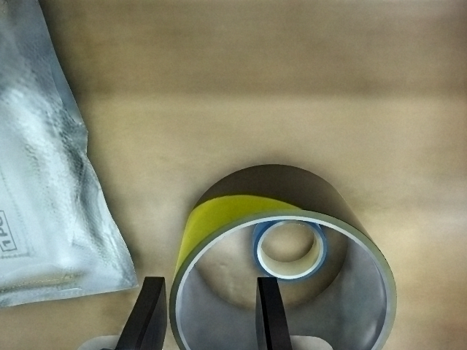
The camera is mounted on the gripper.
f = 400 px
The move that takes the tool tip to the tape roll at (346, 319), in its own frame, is 0.059 meters to the right, 0.032 meters down and 0.027 meters forward.
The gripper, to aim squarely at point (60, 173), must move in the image up.
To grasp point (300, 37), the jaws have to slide right.
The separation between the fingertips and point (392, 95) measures 0.117 meters.
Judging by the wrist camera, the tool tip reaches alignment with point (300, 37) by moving up.
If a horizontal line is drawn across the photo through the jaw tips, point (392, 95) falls above it.
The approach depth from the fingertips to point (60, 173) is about 0.044 meters.
